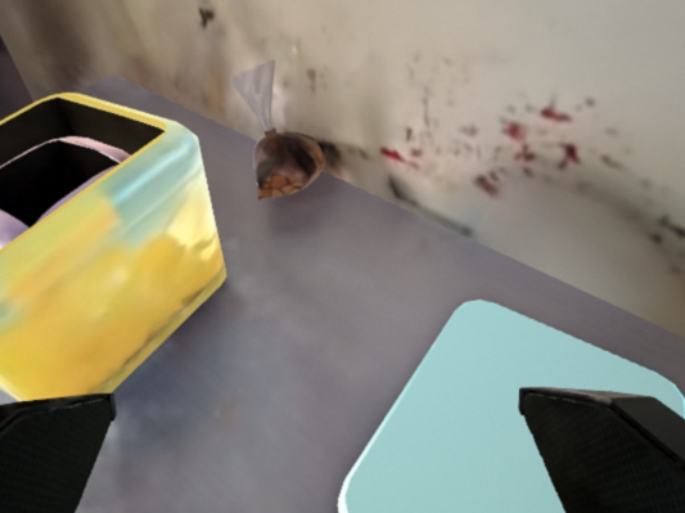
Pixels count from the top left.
Relative to my fingers, the knotted bag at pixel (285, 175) is on my left.
Lining the jaws up with pixel (62, 196) requires a translation of 0.20 m left and 0.02 m up.
The remaining forward travel before the fingers are even with the knotted bag is 0.36 m.
The forward distance from the fingertips along the gripper's axis to pixel (62, 196) is 0.28 m.
In the pointing direction, the distance still to close between the jaws and pixel (37, 367) is 0.17 m.
With respect to the gripper tips, the lateral displacement of pixel (37, 367) is 0.16 m left.
